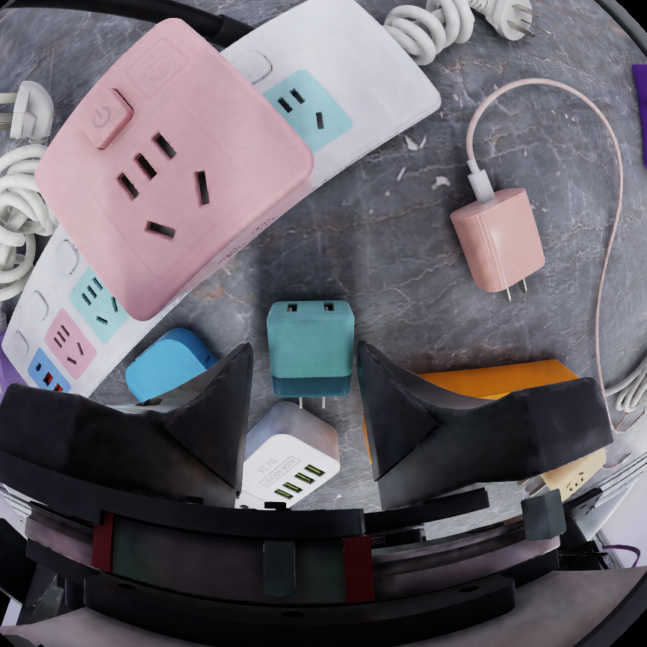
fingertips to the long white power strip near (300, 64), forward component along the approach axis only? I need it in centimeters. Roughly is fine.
6 centimeters.
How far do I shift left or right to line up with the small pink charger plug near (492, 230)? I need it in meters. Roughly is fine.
0.09 meters right.
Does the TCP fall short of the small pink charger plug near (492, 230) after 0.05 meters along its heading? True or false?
False.
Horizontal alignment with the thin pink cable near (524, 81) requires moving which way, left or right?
Right.
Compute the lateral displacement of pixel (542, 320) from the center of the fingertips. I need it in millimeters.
163 millimeters right.
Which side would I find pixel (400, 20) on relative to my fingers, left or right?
Right.
